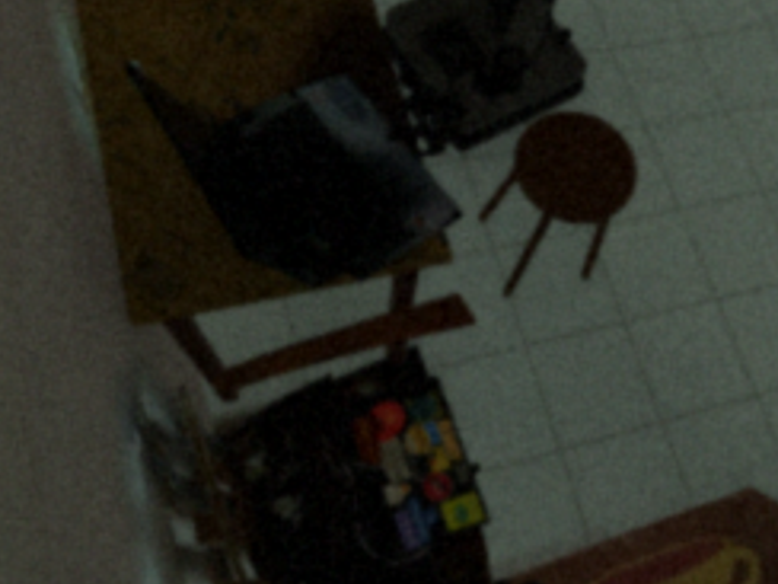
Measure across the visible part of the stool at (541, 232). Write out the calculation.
True size: about 55.9 cm
Endpoints: (508, 296), (601, 118)
Size in the image = sqrt((601 - 508)^2 + (296 - 118)^2) = 201 px
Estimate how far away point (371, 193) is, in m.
1.265
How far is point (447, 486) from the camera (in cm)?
147.1
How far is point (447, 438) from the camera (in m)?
1.505
